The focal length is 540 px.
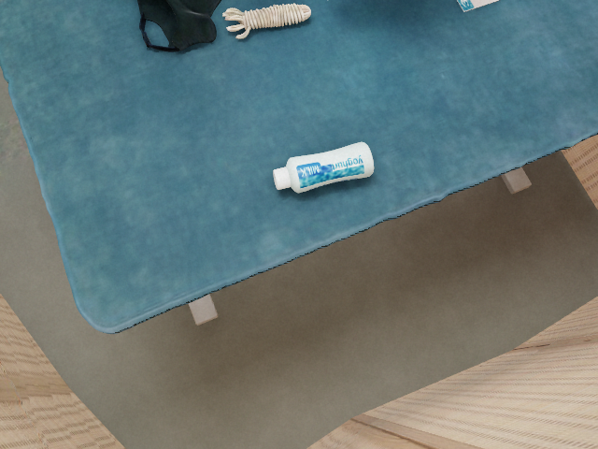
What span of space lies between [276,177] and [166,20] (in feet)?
1.369

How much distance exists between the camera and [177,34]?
103.1cm

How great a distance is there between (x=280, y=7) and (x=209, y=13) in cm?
14.6

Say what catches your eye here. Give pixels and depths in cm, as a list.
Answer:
- black cap (199, 26): 104.2 cm
- white bottle (314, 167): 94.0 cm

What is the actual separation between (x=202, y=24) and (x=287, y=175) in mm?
358

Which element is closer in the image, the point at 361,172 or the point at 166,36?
the point at 361,172

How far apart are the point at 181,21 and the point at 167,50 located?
0.062 metres

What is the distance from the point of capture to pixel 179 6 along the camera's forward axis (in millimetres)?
1038

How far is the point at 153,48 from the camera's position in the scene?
41.59 inches

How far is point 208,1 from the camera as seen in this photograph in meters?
1.093

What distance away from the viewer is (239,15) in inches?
42.39

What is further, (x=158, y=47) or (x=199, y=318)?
(x=199, y=318)

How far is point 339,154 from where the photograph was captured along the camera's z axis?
95.3 centimetres

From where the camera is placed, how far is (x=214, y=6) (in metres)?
1.096

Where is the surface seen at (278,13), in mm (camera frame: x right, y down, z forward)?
(-39, -414, 1061)

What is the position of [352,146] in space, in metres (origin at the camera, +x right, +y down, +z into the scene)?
(0.096, -0.139, 0.964)

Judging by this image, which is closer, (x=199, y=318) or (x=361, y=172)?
(x=361, y=172)

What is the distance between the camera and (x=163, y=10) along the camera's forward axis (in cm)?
108.0
